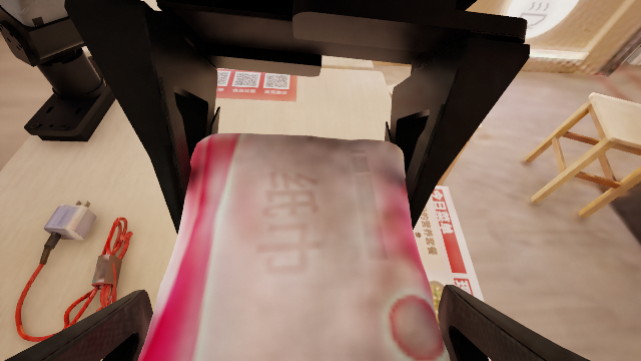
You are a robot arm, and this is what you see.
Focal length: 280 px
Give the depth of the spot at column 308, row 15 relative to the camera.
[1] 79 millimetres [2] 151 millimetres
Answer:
[1] 79 millimetres
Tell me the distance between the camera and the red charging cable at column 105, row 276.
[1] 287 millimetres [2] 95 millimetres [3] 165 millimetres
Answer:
[1] 287 millimetres
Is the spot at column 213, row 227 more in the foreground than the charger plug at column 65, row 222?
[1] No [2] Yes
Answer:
[2] Yes
